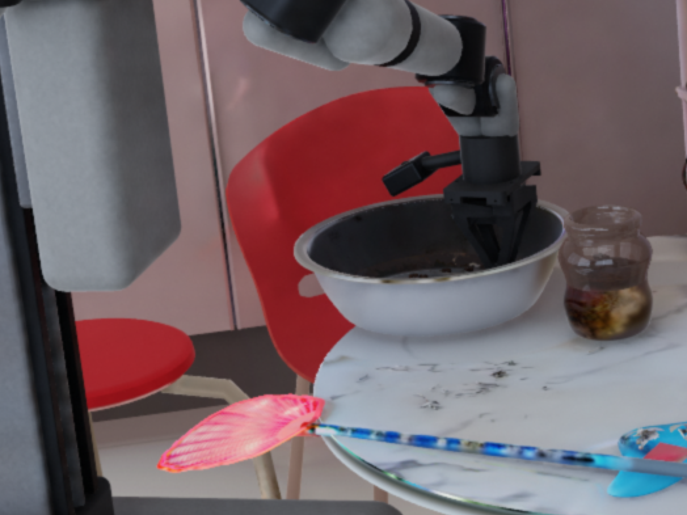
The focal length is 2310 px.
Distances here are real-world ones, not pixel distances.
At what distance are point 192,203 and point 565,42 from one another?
21.79 inches

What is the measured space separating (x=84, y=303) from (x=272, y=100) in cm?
38.3

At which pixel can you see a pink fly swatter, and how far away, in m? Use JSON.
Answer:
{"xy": [270, 418], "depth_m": 2.040}

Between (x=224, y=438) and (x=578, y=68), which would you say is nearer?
(x=224, y=438)

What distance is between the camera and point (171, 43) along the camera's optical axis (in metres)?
3.078

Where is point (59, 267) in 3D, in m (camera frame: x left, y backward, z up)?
(0.263, -2.134, -0.010)

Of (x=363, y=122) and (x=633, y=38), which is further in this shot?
(x=633, y=38)

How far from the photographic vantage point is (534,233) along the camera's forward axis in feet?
7.540

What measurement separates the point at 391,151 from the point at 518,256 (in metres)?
0.597

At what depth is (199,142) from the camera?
312.2cm

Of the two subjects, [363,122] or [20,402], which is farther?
[363,122]

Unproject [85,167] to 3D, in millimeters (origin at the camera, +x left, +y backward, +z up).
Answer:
(234, -2094, 82)

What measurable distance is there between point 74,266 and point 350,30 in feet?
1.291

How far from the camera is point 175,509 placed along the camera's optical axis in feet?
8.167

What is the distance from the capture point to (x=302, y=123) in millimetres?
2845

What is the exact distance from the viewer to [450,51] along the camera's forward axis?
206.4 cm

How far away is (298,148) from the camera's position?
283.5cm

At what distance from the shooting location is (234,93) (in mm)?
3107
